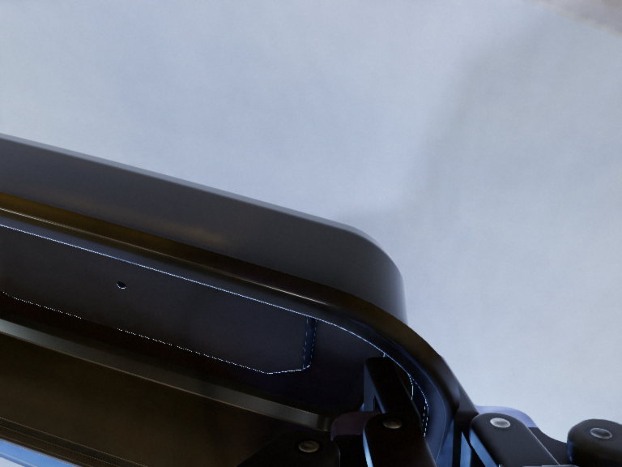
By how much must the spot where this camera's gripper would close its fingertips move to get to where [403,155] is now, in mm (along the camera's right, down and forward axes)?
(6, -71, 38)

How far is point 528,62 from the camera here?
17.2cm

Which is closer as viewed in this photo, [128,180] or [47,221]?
[47,221]

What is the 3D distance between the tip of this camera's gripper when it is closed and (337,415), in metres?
0.070

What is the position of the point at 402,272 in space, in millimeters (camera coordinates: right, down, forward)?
(38, 16, 247)

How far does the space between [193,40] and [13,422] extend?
0.164m

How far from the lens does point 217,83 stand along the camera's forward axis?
208mm

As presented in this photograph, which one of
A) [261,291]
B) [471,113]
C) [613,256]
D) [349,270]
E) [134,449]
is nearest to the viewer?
[261,291]

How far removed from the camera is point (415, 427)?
4.71 inches

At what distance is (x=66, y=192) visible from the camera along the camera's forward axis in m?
0.146

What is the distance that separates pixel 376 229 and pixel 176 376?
10.1 cm

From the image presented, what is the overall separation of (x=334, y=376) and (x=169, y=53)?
12.7cm

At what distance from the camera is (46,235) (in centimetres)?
12.5

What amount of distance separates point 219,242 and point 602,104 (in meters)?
0.119

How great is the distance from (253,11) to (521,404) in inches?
8.54

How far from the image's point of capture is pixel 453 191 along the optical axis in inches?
8.30

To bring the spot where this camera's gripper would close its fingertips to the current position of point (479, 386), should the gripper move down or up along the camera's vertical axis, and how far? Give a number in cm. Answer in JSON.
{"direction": "down", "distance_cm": 2.9}

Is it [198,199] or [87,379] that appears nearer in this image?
[198,199]

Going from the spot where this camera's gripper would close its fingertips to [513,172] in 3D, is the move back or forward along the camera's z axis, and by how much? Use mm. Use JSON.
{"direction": "forward", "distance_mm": 30}

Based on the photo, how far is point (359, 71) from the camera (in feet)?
0.621

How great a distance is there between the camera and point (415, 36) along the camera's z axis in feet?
0.577

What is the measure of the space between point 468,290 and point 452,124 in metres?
0.079

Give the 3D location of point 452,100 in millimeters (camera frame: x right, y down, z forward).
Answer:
(44, -42, 187)

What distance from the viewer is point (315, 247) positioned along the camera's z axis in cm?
14.3

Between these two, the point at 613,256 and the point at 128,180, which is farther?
the point at 613,256

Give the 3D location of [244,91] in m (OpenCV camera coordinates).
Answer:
(-0.023, -0.049, 0.207)

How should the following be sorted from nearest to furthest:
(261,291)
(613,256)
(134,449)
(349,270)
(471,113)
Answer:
(261,291) → (349,270) → (471,113) → (613,256) → (134,449)
